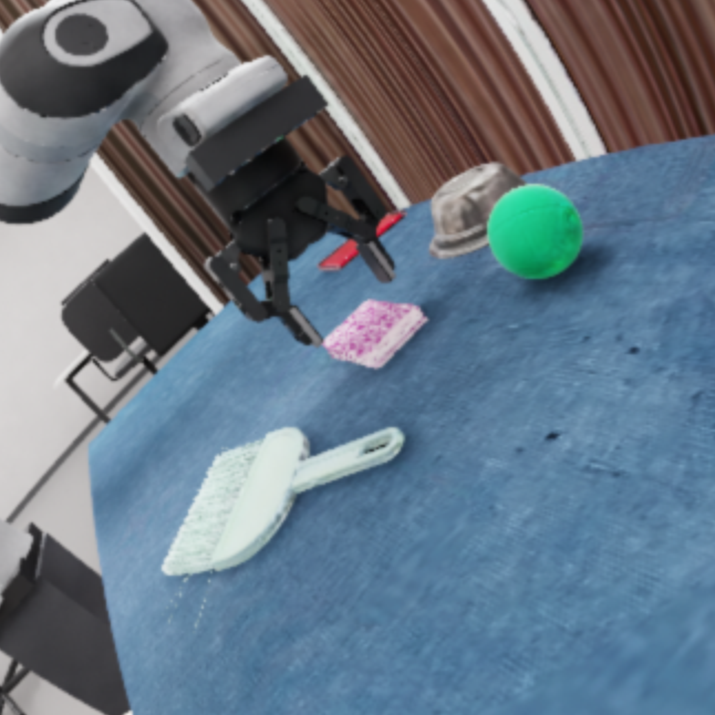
Input: whats closer to the camera the green ball near (552, 240) or the spot at pixel (479, 676)
a: the spot at pixel (479, 676) b: the green ball near (552, 240)
Output: a: the spot at pixel (479, 676)
Input: Depth to the light green hand brush near (226, 525), please.
a: 320 mm b: 149 mm
Output: a: 320 mm
Input: depth of the spot at pixel (536, 240) relative to the spot at pixel (629, 693), how much more
a: 326 mm b: 581 mm c: 183 mm
Output: c: 183 mm
Input: Who's closer to the camera, the spot at pixel (386, 680) or the spot at pixel (240, 434)?
a: the spot at pixel (240, 434) b: the spot at pixel (386, 680)
Output: b: the spot at pixel (386, 680)
